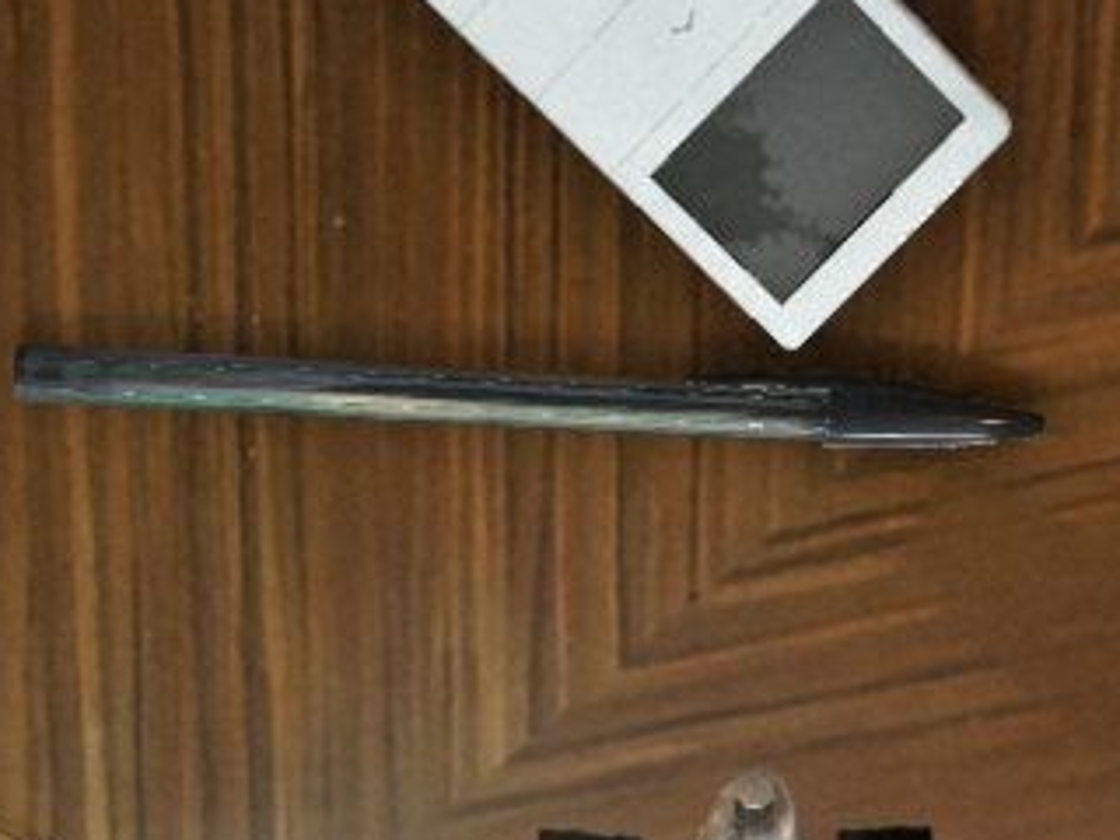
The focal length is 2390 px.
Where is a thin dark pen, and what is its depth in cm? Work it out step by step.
Position in the image: (691, 411)
Opposite edges: (14, 373), (825, 415)
Apparent span = √((825 − 14)² + (415 − 373)²) = 812 px
Physical span ≈ 11.4 cm
Distance = focal length × physical span ÷ apparent span = 2390 × 11.4 ÷ 812 = 33.6 cm
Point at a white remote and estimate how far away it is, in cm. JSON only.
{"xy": [691, 43], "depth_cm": 32.0}
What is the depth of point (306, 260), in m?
0.34
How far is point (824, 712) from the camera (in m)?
0.37
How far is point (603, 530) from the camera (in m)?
0.36
